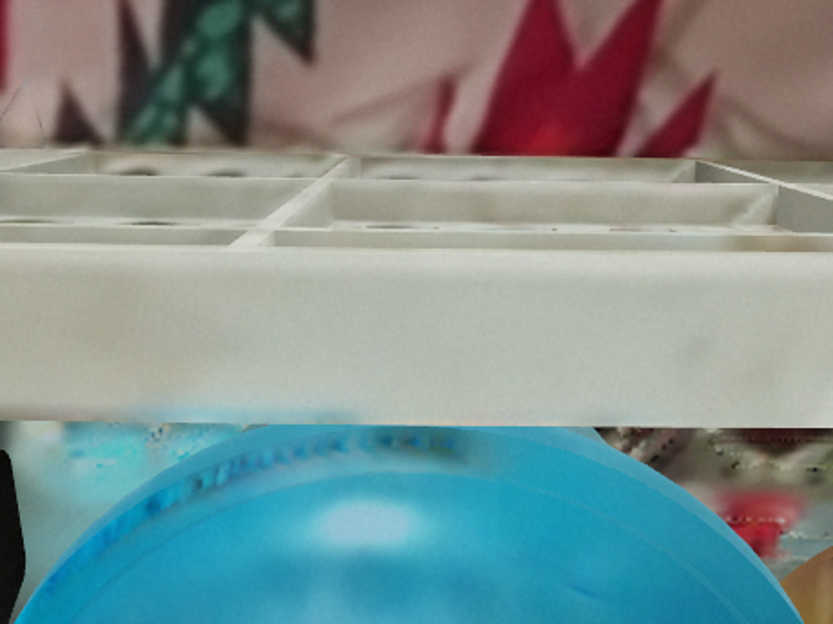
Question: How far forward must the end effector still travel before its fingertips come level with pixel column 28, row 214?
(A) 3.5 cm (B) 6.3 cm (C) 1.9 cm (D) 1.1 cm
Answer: A

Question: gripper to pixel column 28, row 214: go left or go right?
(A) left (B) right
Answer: A

